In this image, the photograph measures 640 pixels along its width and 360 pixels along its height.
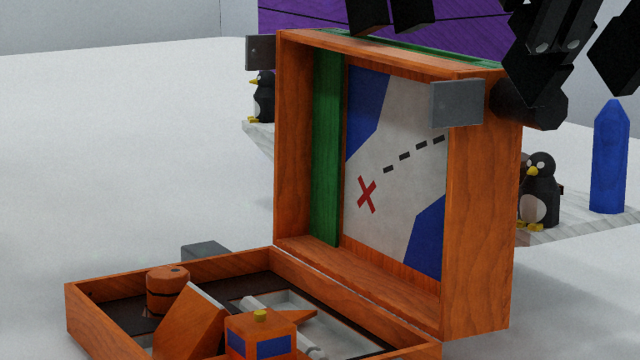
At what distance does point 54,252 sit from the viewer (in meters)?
0.518

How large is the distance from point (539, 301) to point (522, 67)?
16.7cm

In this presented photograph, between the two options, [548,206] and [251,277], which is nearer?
[548,206]

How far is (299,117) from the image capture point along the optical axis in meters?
0.450

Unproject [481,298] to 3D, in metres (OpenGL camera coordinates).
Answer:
(0.053, -0.039, -0.366)

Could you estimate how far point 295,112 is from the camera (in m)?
0.449

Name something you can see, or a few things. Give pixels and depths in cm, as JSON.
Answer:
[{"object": "penguin", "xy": [537, 217], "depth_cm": 40.5}, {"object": "case", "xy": [499, 118], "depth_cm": 35.1}, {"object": "long whitish-grey board", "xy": [573, 215], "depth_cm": 42.3}]

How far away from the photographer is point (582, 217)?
42.0cm

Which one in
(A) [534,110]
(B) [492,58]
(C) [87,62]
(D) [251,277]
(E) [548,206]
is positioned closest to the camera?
(A) [534,110]

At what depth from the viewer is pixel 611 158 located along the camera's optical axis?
0.418m

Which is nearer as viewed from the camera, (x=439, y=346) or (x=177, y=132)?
(x=439, y=346)

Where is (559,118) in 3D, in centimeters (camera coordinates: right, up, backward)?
(7.2, 1.8, -33.6)

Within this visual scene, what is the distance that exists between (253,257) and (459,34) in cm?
24.0

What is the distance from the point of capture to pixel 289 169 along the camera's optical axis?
454 millimetres

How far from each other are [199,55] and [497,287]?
0.765 meters

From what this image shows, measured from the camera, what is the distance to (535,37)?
0.282 metres

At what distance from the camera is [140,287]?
43.1 centimetres

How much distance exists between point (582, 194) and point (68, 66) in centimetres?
68.5
